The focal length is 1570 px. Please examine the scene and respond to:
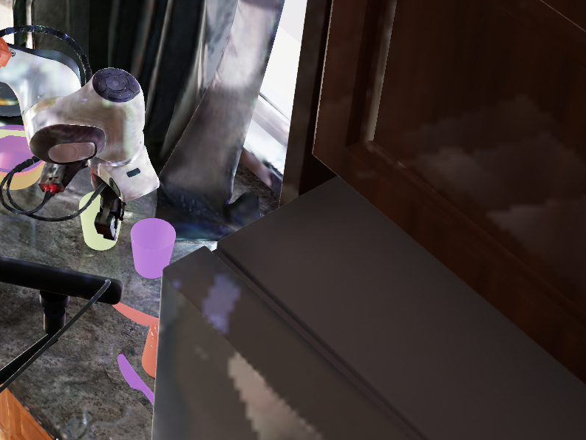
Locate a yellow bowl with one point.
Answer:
[28, 180]

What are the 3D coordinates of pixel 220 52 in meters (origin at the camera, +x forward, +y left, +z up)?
(2.679, 0.124, 0.286)

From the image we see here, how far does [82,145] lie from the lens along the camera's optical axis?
230.4 cm

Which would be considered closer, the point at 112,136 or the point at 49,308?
the point at 49,308

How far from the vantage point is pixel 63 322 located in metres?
2.06

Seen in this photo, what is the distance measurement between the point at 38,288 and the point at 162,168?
0.88 m

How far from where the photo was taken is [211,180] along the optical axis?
2.72 metres

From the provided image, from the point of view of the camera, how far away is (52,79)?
2.33m

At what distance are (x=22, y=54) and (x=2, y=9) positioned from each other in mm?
390

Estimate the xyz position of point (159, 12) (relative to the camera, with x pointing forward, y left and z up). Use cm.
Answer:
(276.7, 23.6, 36.5)

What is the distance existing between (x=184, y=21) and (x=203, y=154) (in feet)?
0.78

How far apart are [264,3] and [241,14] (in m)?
0.06

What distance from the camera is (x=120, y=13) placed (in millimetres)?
2869

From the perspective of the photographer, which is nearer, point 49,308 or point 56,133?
point 49,308

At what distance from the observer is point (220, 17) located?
261.8 cm

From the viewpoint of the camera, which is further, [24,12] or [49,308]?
[24,12]

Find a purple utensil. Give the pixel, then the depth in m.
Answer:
(140, 386), 2.519 m

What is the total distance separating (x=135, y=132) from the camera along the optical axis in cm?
234.0

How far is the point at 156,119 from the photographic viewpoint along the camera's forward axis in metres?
2.90

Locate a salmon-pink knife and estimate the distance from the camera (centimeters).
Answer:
[141,319], 250.9 centimeters

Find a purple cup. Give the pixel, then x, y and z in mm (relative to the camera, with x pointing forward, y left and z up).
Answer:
(148,252), at (2628, 243, -54)
